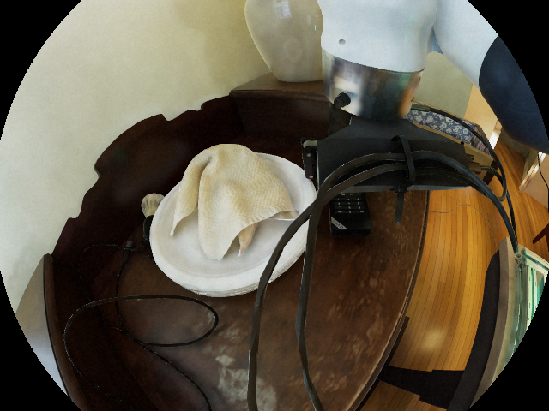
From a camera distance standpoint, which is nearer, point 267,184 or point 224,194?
point 224,194

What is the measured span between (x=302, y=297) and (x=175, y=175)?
380 mm

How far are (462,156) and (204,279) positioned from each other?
0.275m

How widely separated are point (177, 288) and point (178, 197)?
129 mm

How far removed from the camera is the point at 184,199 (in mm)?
253

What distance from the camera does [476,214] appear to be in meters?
1.012

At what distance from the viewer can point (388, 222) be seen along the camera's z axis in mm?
250

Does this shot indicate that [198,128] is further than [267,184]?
Yes

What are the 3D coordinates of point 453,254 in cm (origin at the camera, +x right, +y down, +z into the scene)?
(122.1, 33.7, 89.6)

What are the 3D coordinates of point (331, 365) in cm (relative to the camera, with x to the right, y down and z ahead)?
(6.0, 16.8, 14.9)

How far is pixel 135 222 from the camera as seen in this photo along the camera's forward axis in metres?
0.320

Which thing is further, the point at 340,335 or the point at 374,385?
the point at 374,385

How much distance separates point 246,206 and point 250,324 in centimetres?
14.3

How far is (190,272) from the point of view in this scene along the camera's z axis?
20.4 cm

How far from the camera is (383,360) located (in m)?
0.140

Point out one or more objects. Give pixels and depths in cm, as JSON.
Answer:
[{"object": "black cable", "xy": [127, 253], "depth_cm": 27.6}, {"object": "cream cloth", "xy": [231, 185], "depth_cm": 26.7}]

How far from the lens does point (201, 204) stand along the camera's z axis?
0.248 meters

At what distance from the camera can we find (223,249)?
221mm
